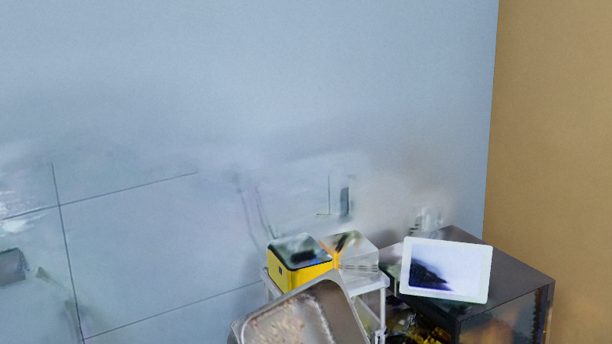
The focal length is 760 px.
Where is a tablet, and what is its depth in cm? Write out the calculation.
Location: (445, 261)
Endpoints: (401, 265), (489, 275)
Apparent size = sqrt((489 - 401)^2 + (275 - 265)^2) = 89 px
Real size: about 25.6 cm
Distance = focal length * real size / apparent size = 760 * 25.6 / 89 = 218.6 cm
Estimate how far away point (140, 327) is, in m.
2.174
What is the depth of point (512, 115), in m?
2.600
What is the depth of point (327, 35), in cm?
220.1
